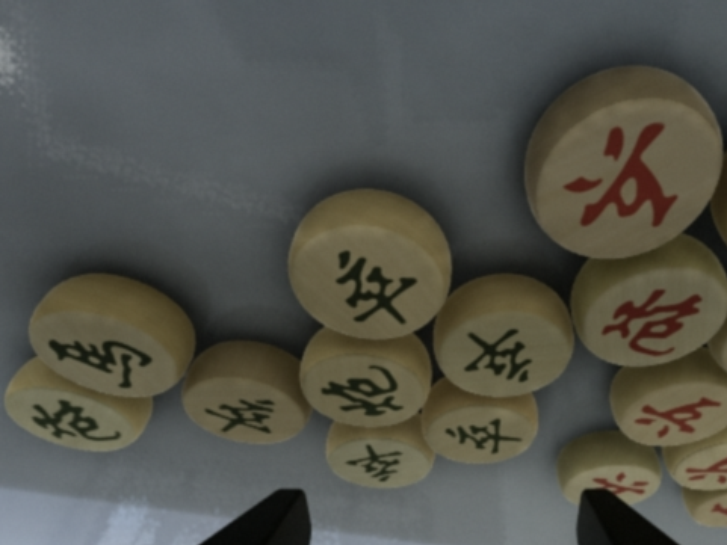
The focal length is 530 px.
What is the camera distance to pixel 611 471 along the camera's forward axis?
15.8 cm

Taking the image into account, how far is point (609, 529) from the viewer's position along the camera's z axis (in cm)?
6.1

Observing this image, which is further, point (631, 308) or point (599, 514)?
point (631, 308)

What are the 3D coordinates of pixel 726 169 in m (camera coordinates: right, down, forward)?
(0.072, -0.021, 0.096)

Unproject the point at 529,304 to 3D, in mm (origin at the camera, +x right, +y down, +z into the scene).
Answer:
(40, 7, 118)

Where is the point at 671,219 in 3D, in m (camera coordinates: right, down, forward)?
(0.061, -0.011, 0.096)

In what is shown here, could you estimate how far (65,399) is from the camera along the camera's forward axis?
0.529 feet

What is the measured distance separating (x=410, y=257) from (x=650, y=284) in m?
0.053

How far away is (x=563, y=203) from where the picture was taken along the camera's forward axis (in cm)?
9.7

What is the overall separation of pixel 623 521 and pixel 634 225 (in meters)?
0.059

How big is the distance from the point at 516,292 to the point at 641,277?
0.092 feet

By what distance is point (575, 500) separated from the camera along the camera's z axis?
173 millimetres

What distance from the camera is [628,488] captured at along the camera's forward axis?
16.4 centimetres

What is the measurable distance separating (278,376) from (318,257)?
4.9 cm

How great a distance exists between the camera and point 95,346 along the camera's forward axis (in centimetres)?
14.4

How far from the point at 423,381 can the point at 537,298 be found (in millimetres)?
39

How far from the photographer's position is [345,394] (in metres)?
0.146

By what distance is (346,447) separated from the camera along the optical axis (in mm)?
164

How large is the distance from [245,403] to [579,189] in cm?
10.7
